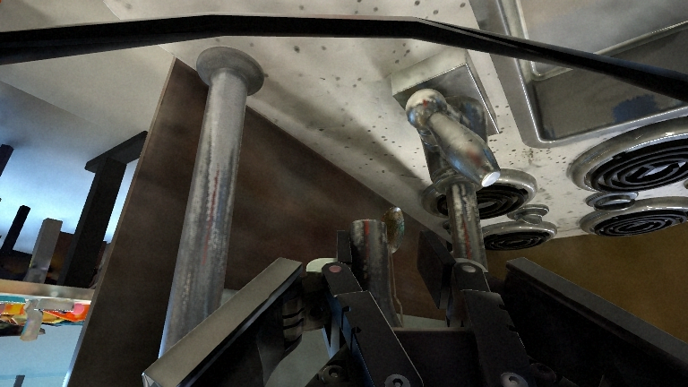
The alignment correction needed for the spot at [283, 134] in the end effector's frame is 6.9 cm to the left and 3.5 cm up.
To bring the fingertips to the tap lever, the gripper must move 3.1 cm to the right, 5.4 cm up and 3.6 cm forward.
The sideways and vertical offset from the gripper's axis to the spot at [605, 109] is 21.0 cm to the right and 5.7 cm up.
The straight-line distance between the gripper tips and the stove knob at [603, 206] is 39.2 cm.
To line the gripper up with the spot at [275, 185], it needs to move 7.3 cm to the left.
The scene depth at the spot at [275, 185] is 27.2 cm.
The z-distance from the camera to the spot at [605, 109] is 28.7 cm.
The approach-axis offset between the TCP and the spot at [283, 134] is 14.5 cm.
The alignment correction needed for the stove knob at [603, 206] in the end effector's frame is 31.4 cm to the right and 6.8 cm down.
